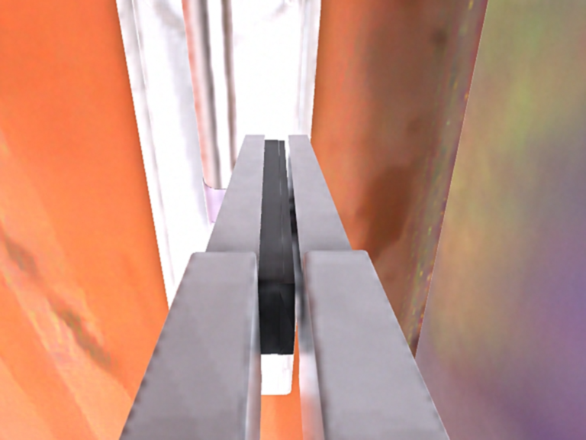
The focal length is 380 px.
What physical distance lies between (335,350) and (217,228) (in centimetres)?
2.6

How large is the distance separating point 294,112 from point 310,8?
0.059 meters

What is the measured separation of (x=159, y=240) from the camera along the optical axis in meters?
0.299

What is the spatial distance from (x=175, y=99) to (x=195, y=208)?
79mm

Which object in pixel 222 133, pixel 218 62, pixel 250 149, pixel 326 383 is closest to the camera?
pixel 326 383

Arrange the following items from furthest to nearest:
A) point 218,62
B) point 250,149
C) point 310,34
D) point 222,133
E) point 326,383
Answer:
point 310,34 > point 222,133 > point 218,62 > point 250,149 > point 326,383

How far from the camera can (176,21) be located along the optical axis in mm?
216

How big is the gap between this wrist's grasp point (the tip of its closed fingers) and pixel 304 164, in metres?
0.017

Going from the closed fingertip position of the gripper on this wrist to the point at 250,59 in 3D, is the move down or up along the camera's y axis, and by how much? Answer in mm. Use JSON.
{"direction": "up", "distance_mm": 83}

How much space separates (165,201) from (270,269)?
249 millimetres

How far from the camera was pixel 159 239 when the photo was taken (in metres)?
0.299

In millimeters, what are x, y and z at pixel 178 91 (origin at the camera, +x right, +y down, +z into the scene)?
(-70, -79, 234)

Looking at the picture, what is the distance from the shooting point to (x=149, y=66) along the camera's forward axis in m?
0.226

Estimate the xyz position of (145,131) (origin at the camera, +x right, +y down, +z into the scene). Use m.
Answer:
(-0.098, -0.059, 0.252)

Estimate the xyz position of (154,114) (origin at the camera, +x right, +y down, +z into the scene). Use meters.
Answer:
(-0.088, -0.066, 0.242)

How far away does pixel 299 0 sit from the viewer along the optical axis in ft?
0.696

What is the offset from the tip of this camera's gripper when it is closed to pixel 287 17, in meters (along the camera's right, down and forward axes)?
(0.000, -0.102, 0.133)

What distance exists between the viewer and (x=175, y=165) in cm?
26.0

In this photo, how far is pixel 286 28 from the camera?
21.9 cm

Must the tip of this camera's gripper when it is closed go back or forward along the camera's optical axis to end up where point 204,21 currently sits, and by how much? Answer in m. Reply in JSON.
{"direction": "forward", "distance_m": 0.083}

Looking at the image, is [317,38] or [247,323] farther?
[317,38]

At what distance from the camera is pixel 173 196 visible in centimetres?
27.3

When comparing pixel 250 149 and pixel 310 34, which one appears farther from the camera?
pixel 310 34

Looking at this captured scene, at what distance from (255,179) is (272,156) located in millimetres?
11

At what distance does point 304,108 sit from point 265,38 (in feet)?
0.161

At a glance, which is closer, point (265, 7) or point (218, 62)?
point (218, 62)

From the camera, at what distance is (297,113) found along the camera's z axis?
0.249m
